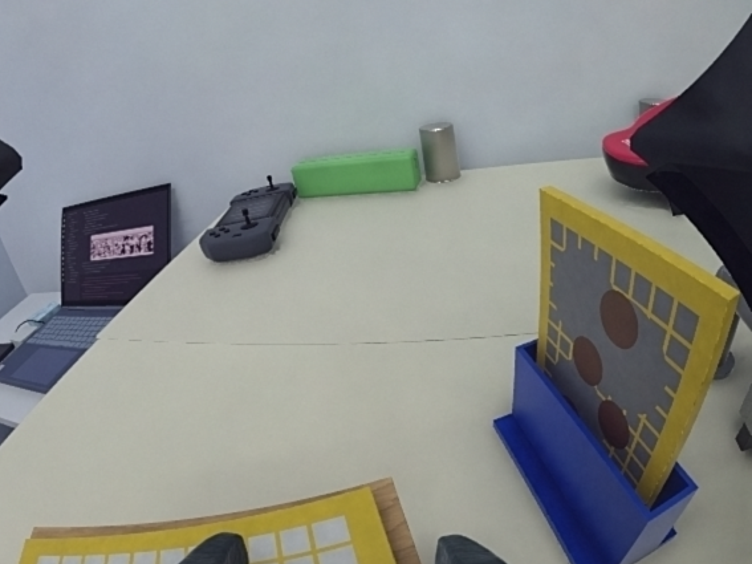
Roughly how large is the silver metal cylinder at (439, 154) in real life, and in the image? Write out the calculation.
Real size ≈ 8.6 cm
Opposite edges: (435, 123), (444, 183)
Apparent size = sqrt((444 - 435)^2 + (183 - 123)^2) = 61 px
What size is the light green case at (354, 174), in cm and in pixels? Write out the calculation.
Real size ≈ 19.5 cm
Opposite edges: (293, 181), (420, 168)
Apparent size = sqrt((420 - 293)^2 + (181 - 168)^2) = 128 px
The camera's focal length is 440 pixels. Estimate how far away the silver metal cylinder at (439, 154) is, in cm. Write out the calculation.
Distance = focal length * real size / apparent size = 440 * 8.6 / 61 = 62.0 cm
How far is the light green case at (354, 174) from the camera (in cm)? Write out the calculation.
Distance = focal length * real size / apparent size = 440 * 19.5 / 128 = 67.0 cm
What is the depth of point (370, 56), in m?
0.610
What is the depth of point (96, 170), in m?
0.840
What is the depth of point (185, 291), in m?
0.473
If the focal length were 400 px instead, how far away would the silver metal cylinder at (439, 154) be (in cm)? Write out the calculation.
Distance = focal length * real size / apparent size = 400 * 8.6 / 61 = 56.4 cm
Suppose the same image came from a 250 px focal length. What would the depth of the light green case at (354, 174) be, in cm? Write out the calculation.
Distance = focal length * real size / apparent size = 250 * 19.5 / 128 = 38.1 cm
